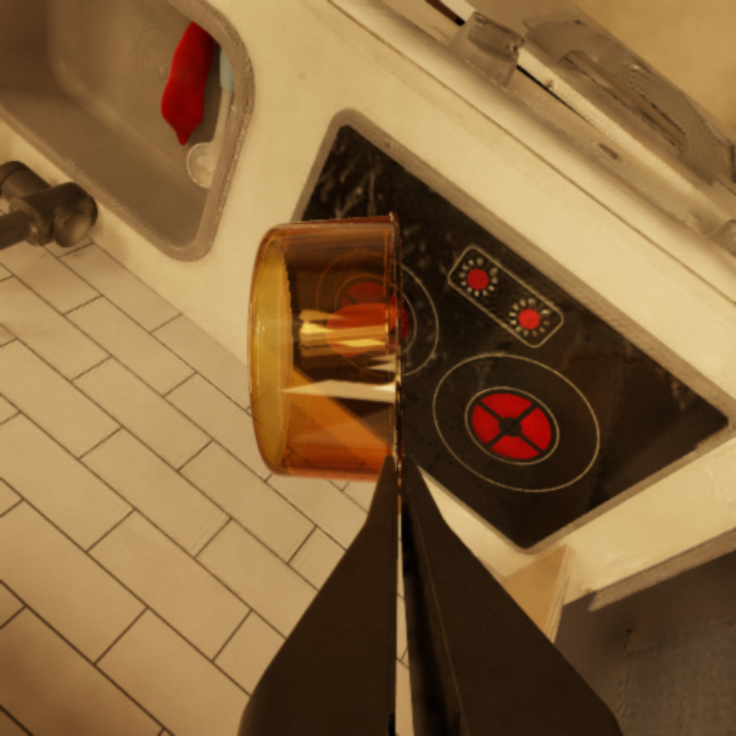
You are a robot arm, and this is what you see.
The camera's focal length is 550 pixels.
Operator: How far from the camera would you say the red chili pepper @ (x=193, y=43) is? Tell me briefly.
Robot: Depth: 38.1 cm.
Operator: i need the depth for the spot at pixel (x=541, y=247)
Tell me briefly.
Robot: It's roughly 29.3 cm from the lens.
Operator: Need to know how much deeper the spot at pixel (x=49, y=191) is than the amber clear pot @ (x=299, y=331). Tell me briefly.
Robot: Around 28.4 cm, I think.
Operator: So is the spot at pixel (x=498, y=161) further from the camera than 10 cm, would you say?
Robot: yes
Operator: The spot at pixel (x=186, y=483) vs the spot at pixel (x=419, y=697), which is nearer the lens? Tell me briefly.
Robot: The spot at pixel (x=419, y=697) is nearer the lens.
Operator: I want to know how far the spot at pixel (x=153, y=128) is from the amber clear pot @ (x=299, y=331). Tell me briefly.
Robot: About 41.8 cm apart.
Operator: How far from the spot at pixel (x=49, y=191) is the red chili pepper @ (x=193, y=43)? Tell me briefly.
Robot: That's roughly 15.6 cm.
